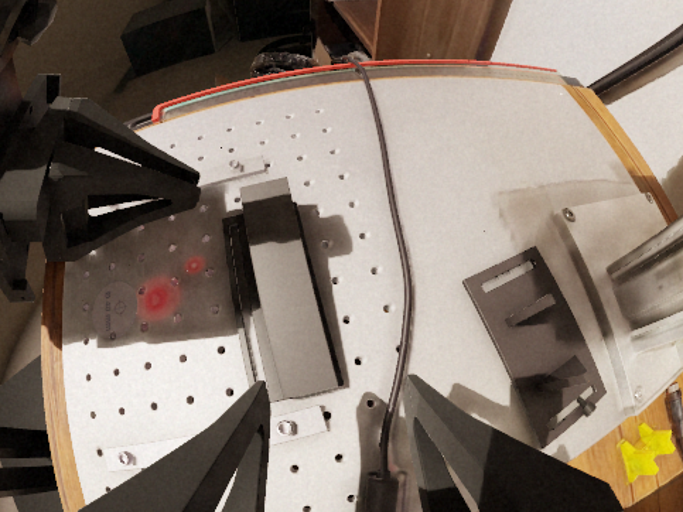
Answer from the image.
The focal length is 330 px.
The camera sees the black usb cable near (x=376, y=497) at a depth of 13.2 cm.
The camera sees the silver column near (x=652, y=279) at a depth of 15.3 cm.
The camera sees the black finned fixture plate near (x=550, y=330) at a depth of 18.5 cm.
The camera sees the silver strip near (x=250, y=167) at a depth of 22.9 cm.
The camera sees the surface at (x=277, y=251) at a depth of 17.9 cm.
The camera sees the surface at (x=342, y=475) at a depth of 15.1 cm.
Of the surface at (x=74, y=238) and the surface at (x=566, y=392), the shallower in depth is the surface at (x=74, y=238).
